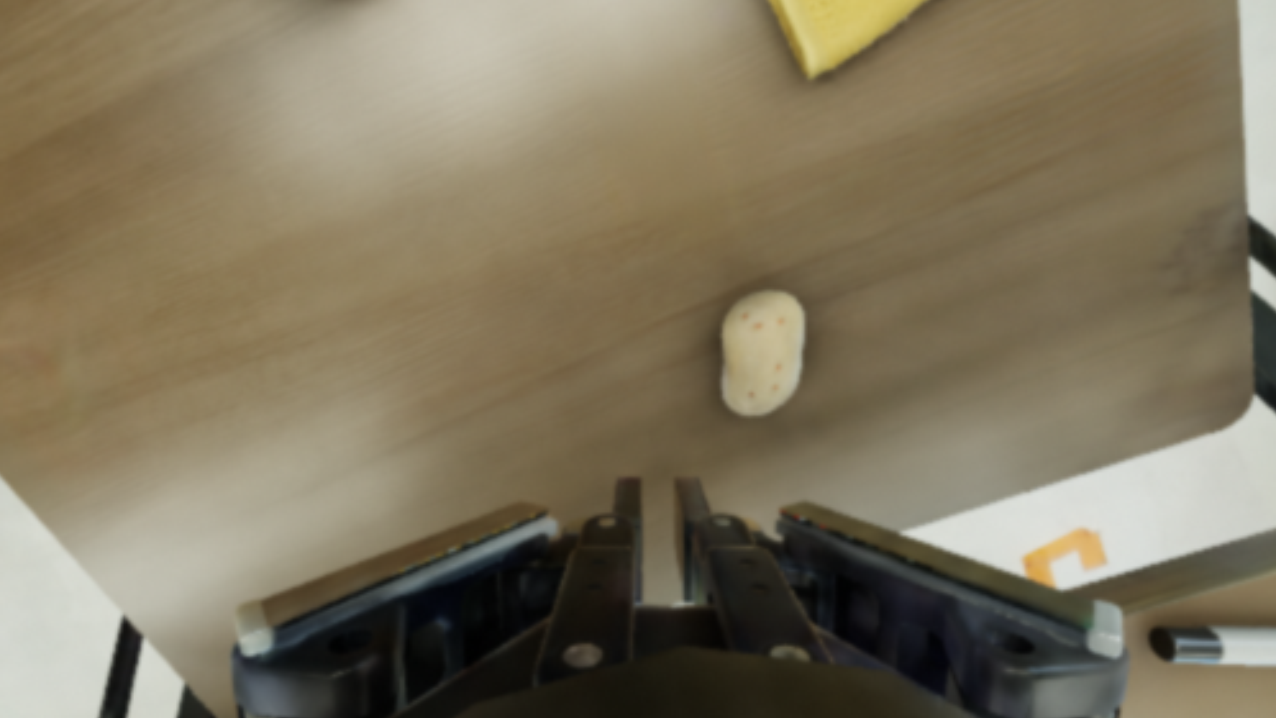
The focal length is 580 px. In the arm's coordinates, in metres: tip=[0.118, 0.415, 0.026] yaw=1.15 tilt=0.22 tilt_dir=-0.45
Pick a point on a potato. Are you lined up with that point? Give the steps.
Potato: at (752, 350)
Spot straight below the gripper: (651, 373)
Error right in the picture ≈ 0.042 m
Error up in the picture ≈ 0.023 m
Picture right, in the arm's axes = (cos(yaw), sin(yaw)) = (cos(1.15), sin(1.15)) = (0.408, 0.913)
Picture up, in the arm's axes = (-sin(yaw), cos(yaw)) = (-0.913, 0.408)
Move = error right * picture right + error up * picture up = 0.042 * (0.408, 0.913) + 0.023 * (-0.913, 0.408) = (-0.004, 0.048) m
Goal = tip + move = (0.118, 0.415) + (-0.004, 0.048) = (0.114, 0.463) m
Distance to move = sqrt((-0.004)^2 + 0.048^2) = 0.048 m
Lined up (within 0.02 m)? 0.048 >= 0.02, so no
